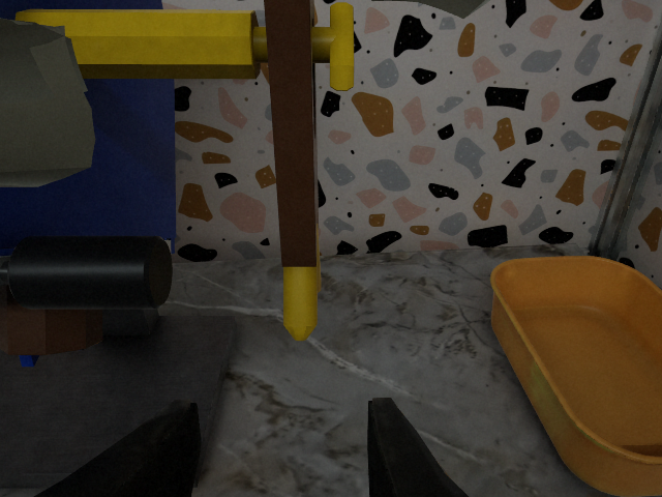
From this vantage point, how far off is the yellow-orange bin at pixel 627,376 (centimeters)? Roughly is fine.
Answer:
about 46 cm
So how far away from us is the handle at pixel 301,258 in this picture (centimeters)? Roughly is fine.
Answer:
about 17 cm
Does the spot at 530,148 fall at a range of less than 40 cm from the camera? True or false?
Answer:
false
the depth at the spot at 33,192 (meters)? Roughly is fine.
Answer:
about 0.15 m
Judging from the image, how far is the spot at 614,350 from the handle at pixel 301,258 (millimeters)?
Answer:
about 453 mm
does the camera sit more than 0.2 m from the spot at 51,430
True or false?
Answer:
true
